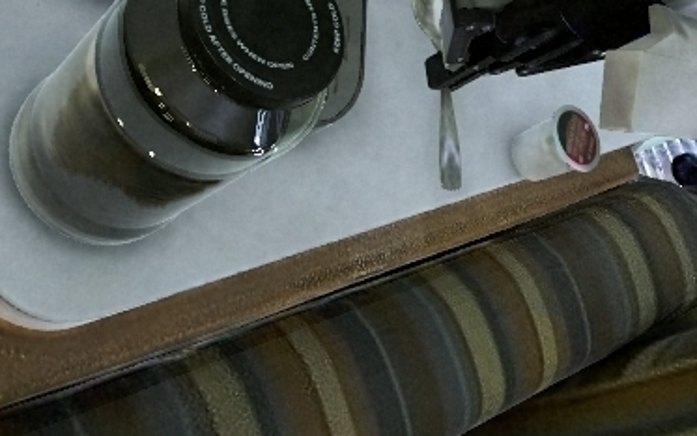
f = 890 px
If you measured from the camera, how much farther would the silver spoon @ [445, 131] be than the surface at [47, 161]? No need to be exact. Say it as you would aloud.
seventeen centimetres
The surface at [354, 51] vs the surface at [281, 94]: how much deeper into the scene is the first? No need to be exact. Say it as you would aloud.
twenty-three centimetres
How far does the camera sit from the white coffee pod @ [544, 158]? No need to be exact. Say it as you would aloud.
sixty-two centimetres
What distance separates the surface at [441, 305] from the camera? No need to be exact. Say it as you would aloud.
sixty-five centimetres
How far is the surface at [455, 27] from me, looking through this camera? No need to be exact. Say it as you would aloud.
forty-seven centimetres
